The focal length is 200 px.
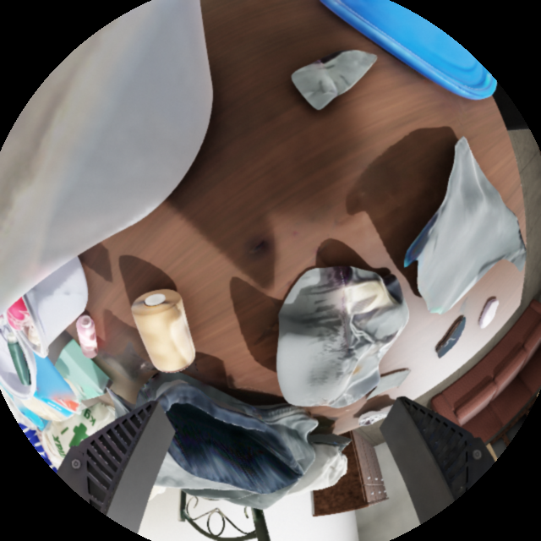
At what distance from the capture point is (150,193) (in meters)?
0.067

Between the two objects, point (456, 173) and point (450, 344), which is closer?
point (456, 173)

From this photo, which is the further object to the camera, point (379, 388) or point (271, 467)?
point (379, 388)

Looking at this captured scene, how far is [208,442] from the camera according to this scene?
0.122 metres

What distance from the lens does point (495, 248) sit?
0.087 metres

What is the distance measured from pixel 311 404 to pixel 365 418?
10.2 cm

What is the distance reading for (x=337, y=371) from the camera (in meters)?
0.112

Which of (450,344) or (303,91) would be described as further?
(450,344)

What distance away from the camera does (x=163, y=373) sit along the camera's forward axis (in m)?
0.149

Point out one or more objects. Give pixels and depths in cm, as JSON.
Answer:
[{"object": "tan thread spool", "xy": [162, 307], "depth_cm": 10.1}, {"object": "green package", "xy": [84, 373], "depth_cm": 14.4}, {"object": "pointed grey fabric scrap", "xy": [346, 66], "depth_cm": 6.5}]

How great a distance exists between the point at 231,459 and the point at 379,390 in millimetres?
149

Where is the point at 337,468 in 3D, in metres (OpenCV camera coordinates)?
(0.071, 0.210, 0.133)

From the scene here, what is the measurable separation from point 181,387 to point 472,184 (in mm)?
244

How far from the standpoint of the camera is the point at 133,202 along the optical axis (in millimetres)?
59

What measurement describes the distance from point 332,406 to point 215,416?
100 millimetres

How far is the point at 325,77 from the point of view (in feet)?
0.227

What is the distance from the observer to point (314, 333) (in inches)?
4.37

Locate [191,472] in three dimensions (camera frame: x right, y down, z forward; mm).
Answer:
(-50, 128, 76)
